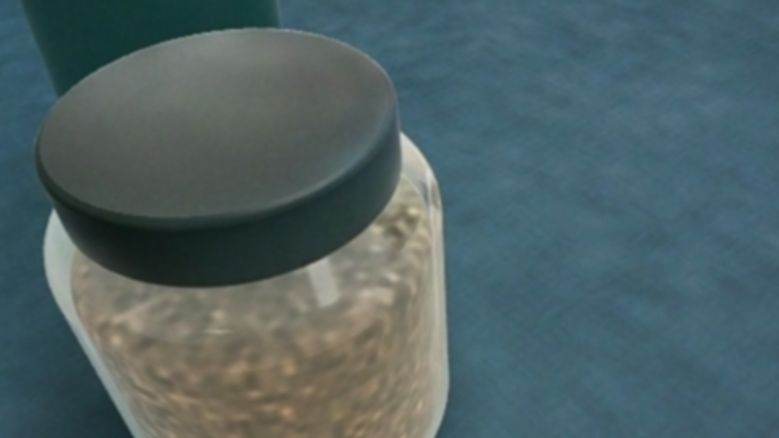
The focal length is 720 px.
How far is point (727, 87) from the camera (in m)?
0.285
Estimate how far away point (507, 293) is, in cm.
21.0
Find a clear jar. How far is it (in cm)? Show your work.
Position in the image: (267, 409)
Endpoints: (104, 384), (445, 308)
Apparent span = sqrt((445 - 104)**2 + (384 - 308)**2) = 349 px
Physical span ~ 6.7 cm
Distance = focal length * physical span / apparent span = 720 * 6.7 / 349 = 13.8 cm
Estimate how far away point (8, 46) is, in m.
0.362
